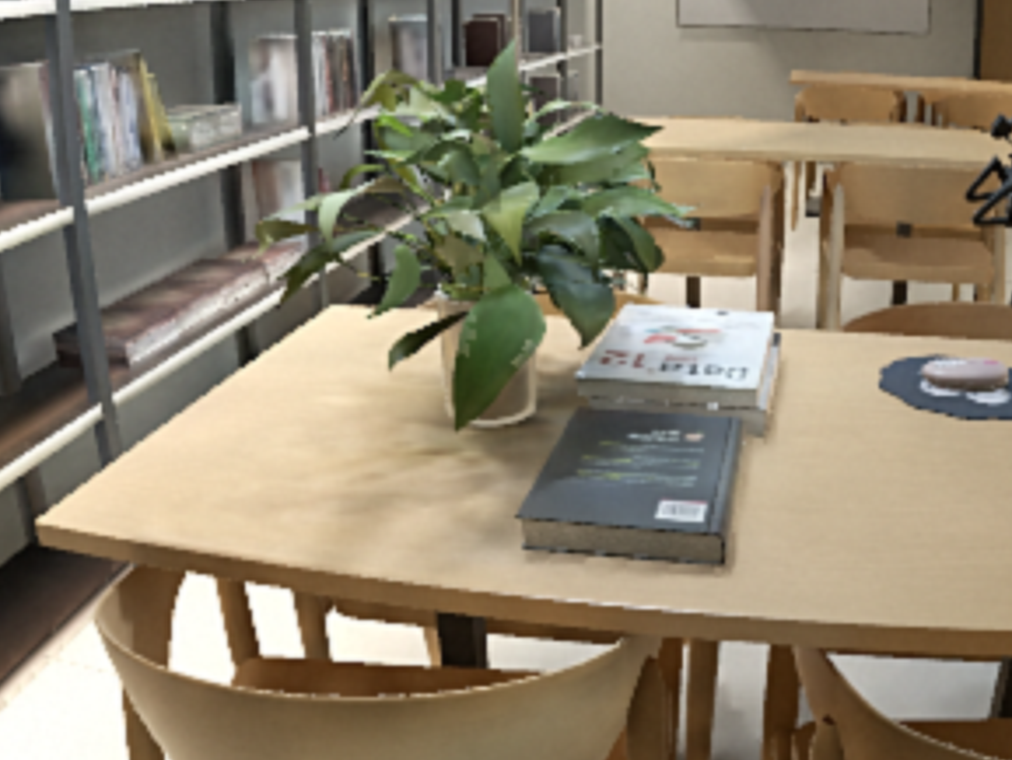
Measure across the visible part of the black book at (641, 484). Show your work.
Physical size ≈ 17.9 cm
Opposite edges: (536, 477), (738, 492)
Size in the image = √((738 - 536)² + (492 - 477)²) = 203 px
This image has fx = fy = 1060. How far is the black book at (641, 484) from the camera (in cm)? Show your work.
Depth = focal length · physical size / size in the image = 1060 · 17.9 / 203 = 93.5 cm
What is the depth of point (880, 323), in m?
1.568
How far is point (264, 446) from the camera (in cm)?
105.5
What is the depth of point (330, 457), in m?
1.036
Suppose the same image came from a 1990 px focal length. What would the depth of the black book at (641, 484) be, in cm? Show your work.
Depth = focal length · physical size / size in the image = 1990 · 17.9 / 203 = 175.5 cm
